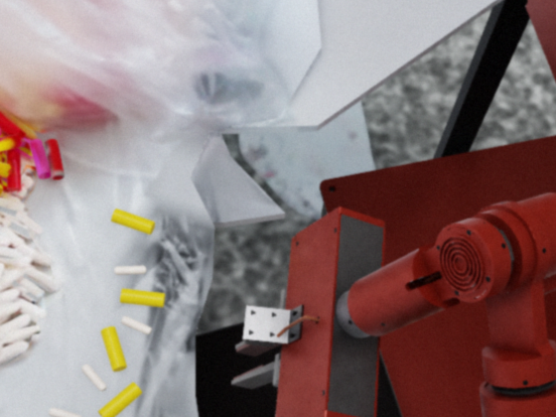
Find the distance between the spot at pixel <496, 21> and the spot at pixel <127, 109>.
a: 0.61 m b: 0.29 m
=> a
For this image, determine the depth of the spot at pixel <551, 145>.
a: 1.72 m b: 3.05 m
=> a
I'd like the distance from the camera to the spot at pixel <391, 260>.
a: 1.61 m b: 2.53 m
=> a
Camera-wise, the spot at pixel <496, 21> or the spot at pixel <194, 71>, which is closer?
a: the spot at pixel <194, 71> b: the spot at pixel <496, 21>
=> a
Is the spot at pixel <127, 109> less than 3 m from the camera?
a: Yes b: No
=> a
